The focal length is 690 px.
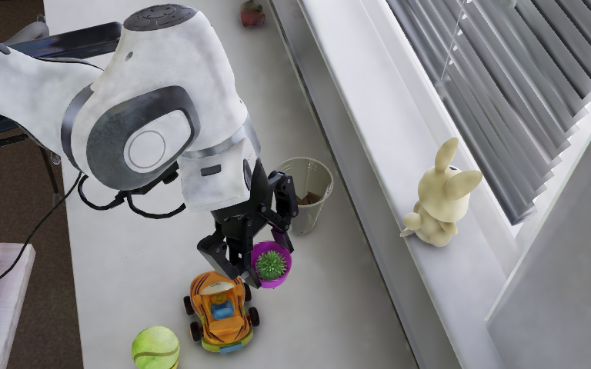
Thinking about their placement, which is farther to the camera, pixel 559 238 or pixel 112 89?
pixel 112 89

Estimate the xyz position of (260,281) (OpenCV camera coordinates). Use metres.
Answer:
(-0.042, 0.117, 0.831)

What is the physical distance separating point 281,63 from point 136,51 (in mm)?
766

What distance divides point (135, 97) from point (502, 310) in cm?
40.1

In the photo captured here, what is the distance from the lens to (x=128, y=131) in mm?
590

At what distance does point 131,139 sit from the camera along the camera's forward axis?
596 millimetres

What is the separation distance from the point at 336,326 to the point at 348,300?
0.046 metres

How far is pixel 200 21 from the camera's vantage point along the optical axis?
0.629 m

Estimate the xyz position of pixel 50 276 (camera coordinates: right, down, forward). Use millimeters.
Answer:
(-720, 270, 2023)

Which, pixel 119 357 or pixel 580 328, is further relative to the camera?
pixel 119 357

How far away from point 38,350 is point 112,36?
1.230m

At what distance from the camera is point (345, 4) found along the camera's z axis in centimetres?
102.1

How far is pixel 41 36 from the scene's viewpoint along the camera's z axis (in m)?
1.228

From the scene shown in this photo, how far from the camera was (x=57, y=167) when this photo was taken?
2.266 m

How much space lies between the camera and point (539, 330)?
0.610 meters

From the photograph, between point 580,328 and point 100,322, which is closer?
point 580,328

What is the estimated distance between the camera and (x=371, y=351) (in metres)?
0.999
